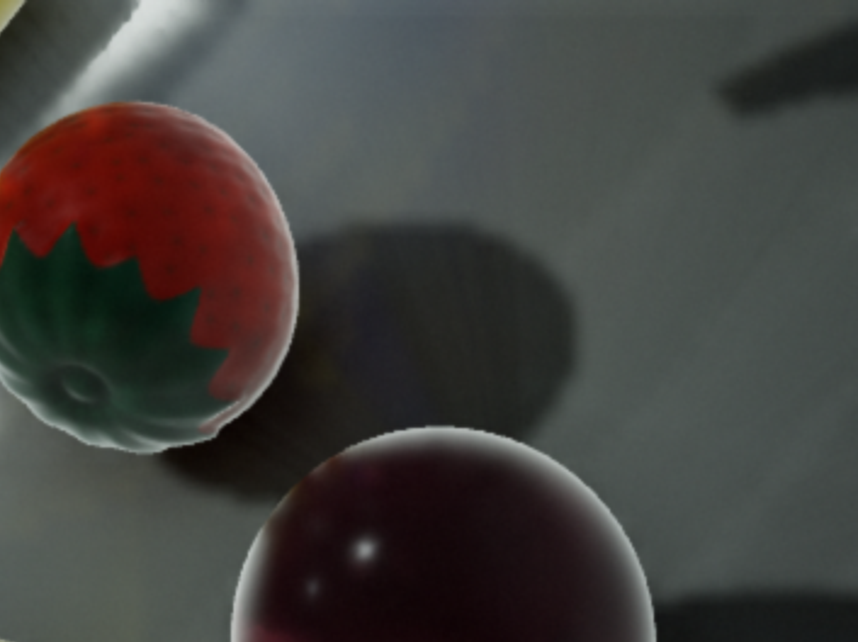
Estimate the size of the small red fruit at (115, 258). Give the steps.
Actual size ≈ 4.6 cm
Edges: (12, 155), (254, 398)
Size in the image = √((254 - 12)² + (398 - 155)²) = 343 px
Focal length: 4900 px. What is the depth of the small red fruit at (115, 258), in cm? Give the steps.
Depth = focal length · actual size / size in the image = 4900 · 4.6 / 343 = 65.7 cm
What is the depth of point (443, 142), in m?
0.69
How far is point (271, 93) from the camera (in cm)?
70.6
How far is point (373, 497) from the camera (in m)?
0.58
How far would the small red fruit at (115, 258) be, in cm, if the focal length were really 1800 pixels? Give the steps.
Depth = focal length · actual size / size in the image = 1800 · 4.6 / 343 = 24.1 cm
